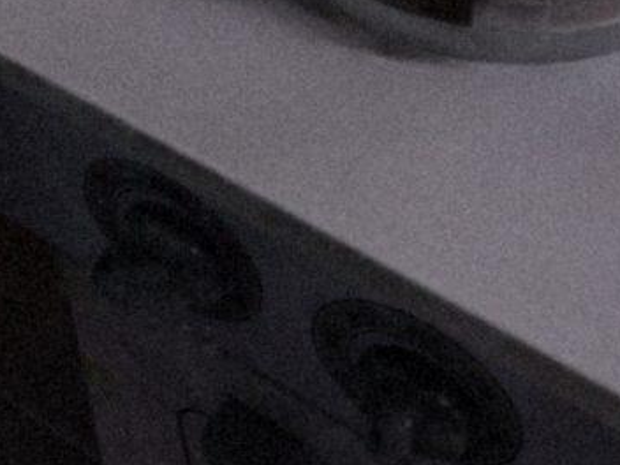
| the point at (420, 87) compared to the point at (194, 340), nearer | point at (420, 87) |
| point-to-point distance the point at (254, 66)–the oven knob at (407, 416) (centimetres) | 9.2 |
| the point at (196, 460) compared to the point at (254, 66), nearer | point at (254, 66) |
